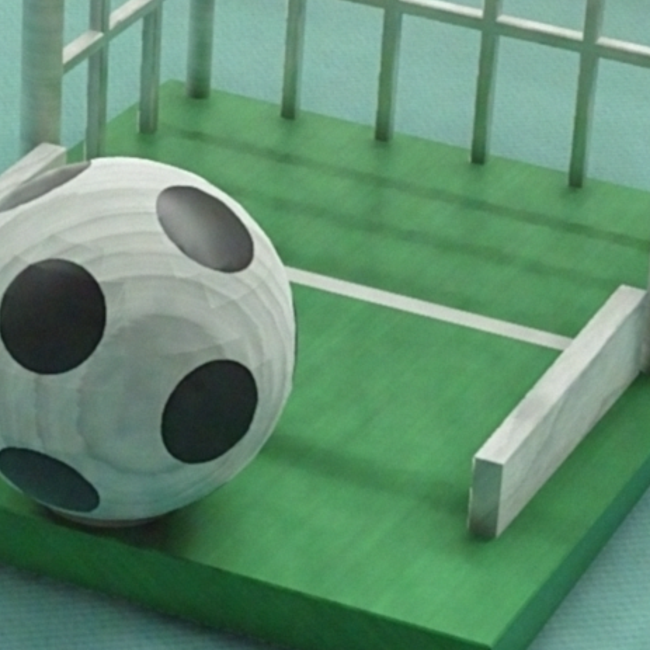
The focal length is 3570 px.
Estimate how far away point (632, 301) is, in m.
0.48
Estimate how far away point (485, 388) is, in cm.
47.8
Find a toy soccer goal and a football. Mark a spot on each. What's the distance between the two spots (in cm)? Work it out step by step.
Toy soccer goal: pixel (430, 385), depth ≈ 47.8 cm
Football: pixel (127, 313), depth ≈ 41.3 cm
Difference in the image plane ≈ 3.8 cm
Depth difference = 47.8 − 41.3 = 6.5 cm
Distance = √(difference in the image plane² + depth difference²) = √(3.8² + 6.5²) = 7.5 cm
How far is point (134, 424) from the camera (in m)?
0.41
